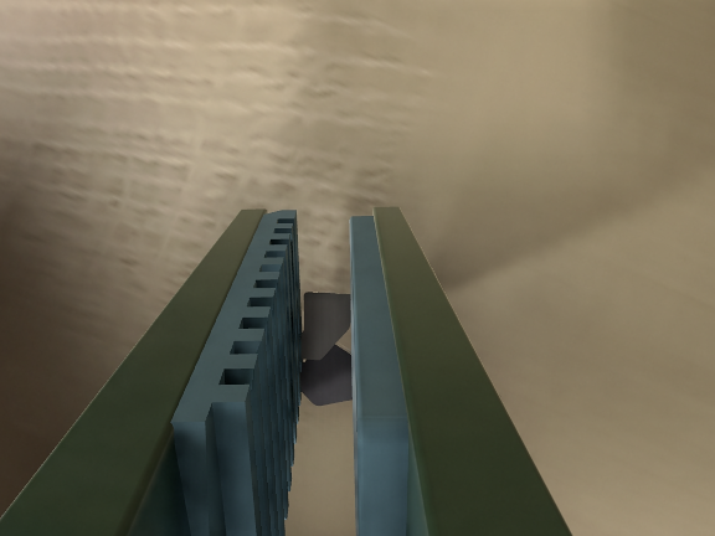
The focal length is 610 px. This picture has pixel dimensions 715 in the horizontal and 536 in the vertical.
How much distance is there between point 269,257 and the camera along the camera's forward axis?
0.06m

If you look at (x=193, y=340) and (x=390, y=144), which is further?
(x=390, y=144)

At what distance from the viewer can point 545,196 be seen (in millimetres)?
103

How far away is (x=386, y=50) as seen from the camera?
102 millimetres

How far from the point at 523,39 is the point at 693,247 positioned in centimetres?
4.5

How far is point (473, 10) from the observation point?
103 millimetres

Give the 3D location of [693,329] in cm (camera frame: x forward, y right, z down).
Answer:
(10.4, 5.6, 1.0)

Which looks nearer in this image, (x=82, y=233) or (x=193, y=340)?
(x=193, y=340)

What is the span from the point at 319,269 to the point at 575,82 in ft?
0.17

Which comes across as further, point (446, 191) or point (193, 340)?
point (446, 191)

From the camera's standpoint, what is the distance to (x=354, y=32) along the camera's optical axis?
102 mm

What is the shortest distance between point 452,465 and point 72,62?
0.324 ft

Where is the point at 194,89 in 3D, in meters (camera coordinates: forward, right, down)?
(0.102, -0.027, -0.030)

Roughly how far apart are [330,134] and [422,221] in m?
0.02

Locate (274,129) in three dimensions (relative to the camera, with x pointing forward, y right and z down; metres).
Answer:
(0.102, -0.014, -0.023)

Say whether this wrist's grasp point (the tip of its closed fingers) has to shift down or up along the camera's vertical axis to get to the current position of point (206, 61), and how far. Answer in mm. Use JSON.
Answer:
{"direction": "up", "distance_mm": 38}

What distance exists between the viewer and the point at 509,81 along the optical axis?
0.338 feet

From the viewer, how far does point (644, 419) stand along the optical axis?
0.10m

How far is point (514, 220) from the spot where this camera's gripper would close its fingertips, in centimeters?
3.9

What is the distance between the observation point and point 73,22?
0.10 m

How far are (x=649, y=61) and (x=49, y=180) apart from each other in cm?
10.3

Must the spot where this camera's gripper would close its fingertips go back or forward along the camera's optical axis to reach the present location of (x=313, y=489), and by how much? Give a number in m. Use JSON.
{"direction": "forward", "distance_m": 0.021}

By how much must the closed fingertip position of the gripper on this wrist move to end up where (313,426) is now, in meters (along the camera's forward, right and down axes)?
(0.021, -0.003, 0.023)

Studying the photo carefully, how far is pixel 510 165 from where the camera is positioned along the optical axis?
103 millimetres
